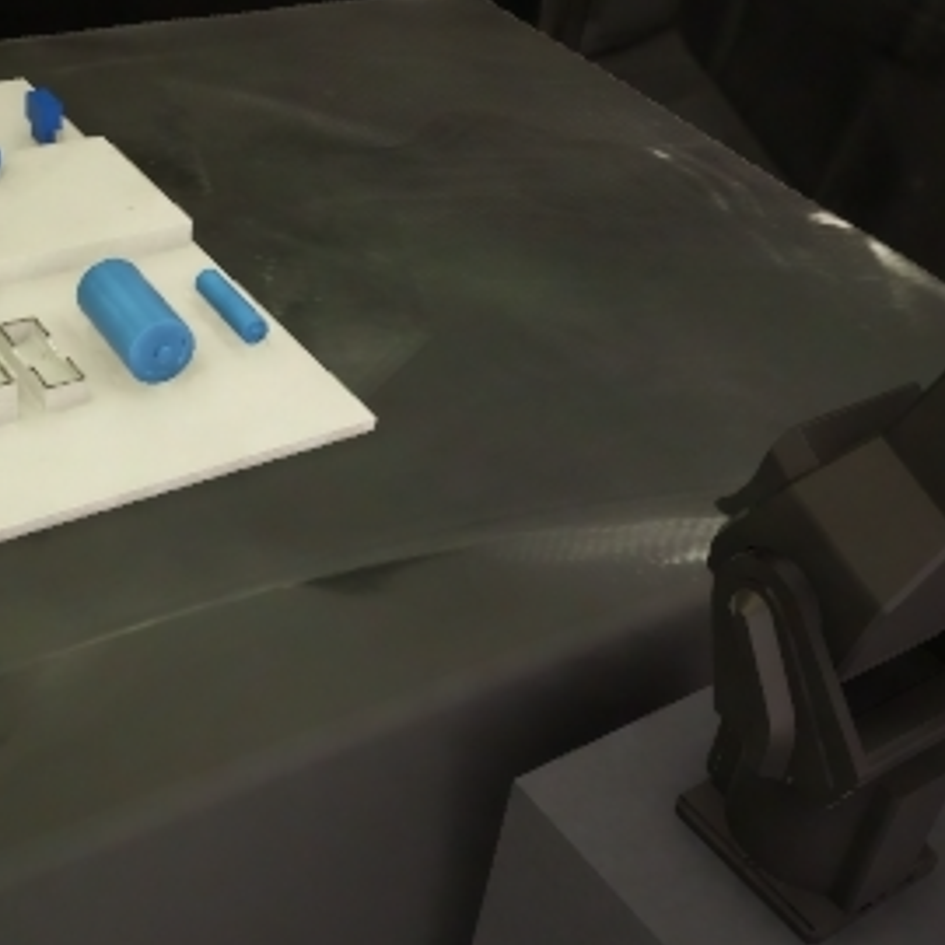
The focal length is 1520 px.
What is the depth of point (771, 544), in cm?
44.3
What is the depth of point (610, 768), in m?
0.533
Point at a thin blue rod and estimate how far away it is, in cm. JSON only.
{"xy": [257, 334], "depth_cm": 70.6}
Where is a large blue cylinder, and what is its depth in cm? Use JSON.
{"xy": [117, 295], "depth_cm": 67.5}
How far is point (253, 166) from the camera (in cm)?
87.4
